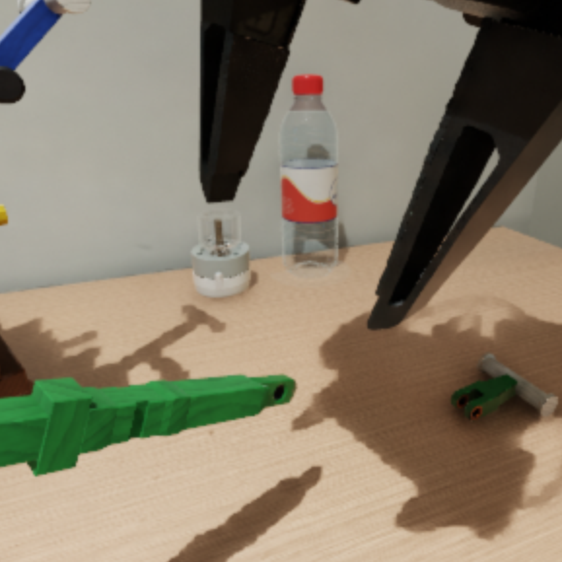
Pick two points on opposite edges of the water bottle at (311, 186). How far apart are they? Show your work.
Physical size ≈ 19.7 cm
Opposite edges: (311, 95), (311, 287)
Size in pixels = 287 − 95 = 192 px
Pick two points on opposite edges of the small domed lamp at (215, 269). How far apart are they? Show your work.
Physical size ≈ 5.6 cm
Opposite edges: (192, 271), (250, 268)
Size in pixels = √((250 − 192)² + (271 − 268)²) = 58 px
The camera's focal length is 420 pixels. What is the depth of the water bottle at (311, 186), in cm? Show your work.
Depth = focal length × physical size ÷ size in pixels = 420 × 19.7 ÷ 192 = 43.1 cm
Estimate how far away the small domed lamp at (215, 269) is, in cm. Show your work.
Depth = focal length × physical size ÷ size in pixels = 420 × 5.6 ÷ 58 = 40.6 cm
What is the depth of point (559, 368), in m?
0.301
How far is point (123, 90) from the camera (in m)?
0.414
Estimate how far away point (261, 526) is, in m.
0.193
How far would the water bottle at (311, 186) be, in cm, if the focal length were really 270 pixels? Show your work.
Depth = focal length × physical size ÷ size in pixels = 270 × 19.7 ÷ 192 = 27.7 cm
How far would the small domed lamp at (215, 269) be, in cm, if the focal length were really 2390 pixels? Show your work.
Depth = focal length × physical size ÷ size in pixels = 2390 × 5.6 ÷ 58 = 230.8 cm
